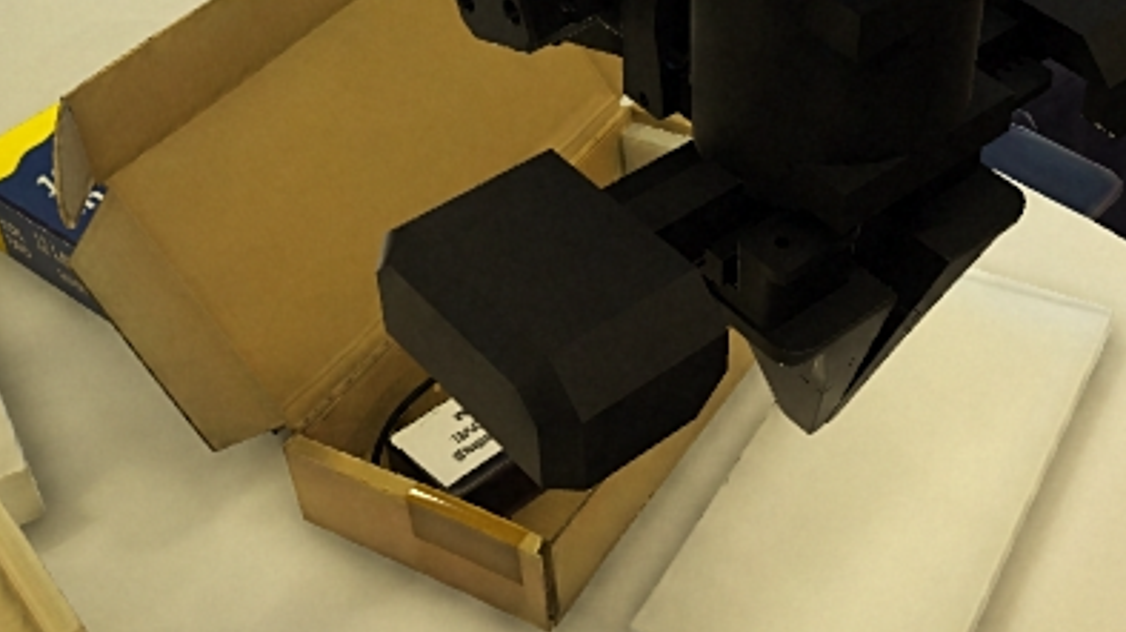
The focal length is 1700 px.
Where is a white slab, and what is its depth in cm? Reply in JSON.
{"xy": [904, 493], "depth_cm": 67.4}
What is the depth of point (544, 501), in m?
0.687
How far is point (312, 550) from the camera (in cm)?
67.2
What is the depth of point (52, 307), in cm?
79.0
